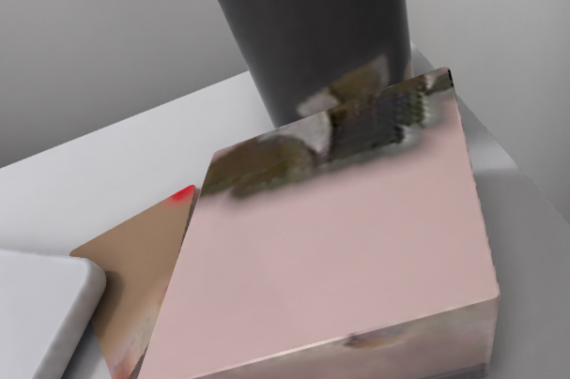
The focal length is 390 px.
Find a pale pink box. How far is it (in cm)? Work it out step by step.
Position in the image: (274, 327)
Edges: (166, 292), (483, 217)
Span in pixels = sqrt((483 - 166)**2 + (292 - 217)**2) = 326 px
Physical span ~ 6.2 cm
Distance from the camera = focal length * physical span / span in pixels = 390 * 6.2 / 326 = 7.4 cm
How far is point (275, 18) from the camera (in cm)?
11.0
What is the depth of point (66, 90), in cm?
141.8
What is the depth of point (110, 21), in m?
1.249
